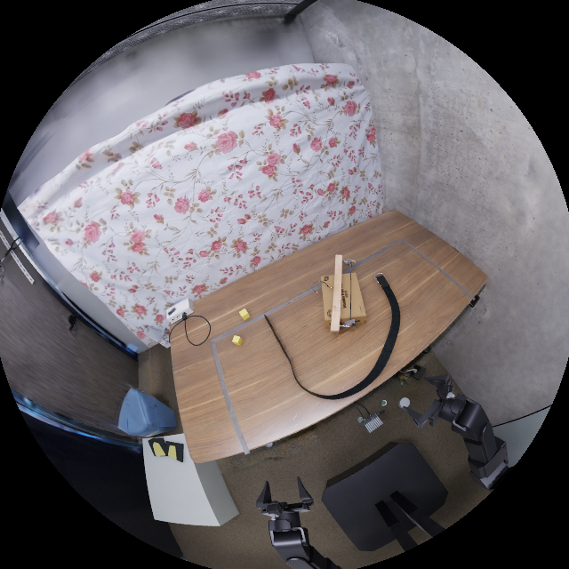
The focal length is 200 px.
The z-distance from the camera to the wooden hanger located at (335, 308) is 66.6 cm.
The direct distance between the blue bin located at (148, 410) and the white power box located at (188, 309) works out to 98.2 cm.
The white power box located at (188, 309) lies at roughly 87.3 cm from the camera.
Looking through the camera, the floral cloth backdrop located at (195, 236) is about 74.1 cm away.
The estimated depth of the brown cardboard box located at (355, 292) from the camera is 70.2 cm.
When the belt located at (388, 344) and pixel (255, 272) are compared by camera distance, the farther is pixel (255, 272).
